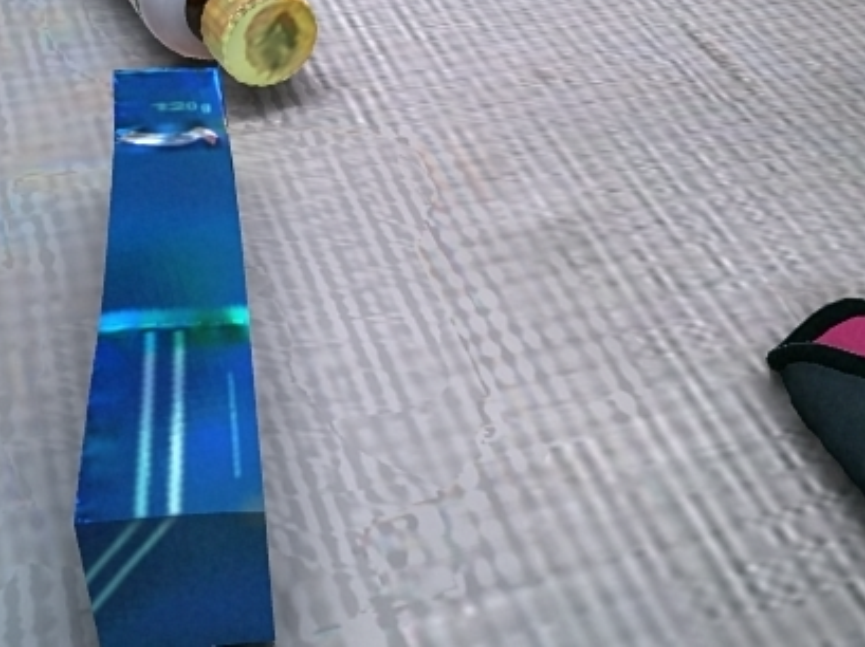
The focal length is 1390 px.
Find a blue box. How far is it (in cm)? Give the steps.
Position in the image: (187, 271)
Endpoints: (93, 364), (251, 351)
Apparent span = √((251 − 93)² + (364 − 351)²) = 159 px
Physical span ≈ 4.0 cm
Depth = focal length × physical span / apparent span = 1390 × 4.0 / 159 = 35.0 cm
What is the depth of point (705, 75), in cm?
56.2
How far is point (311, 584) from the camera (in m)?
0.359
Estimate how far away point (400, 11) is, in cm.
60.9
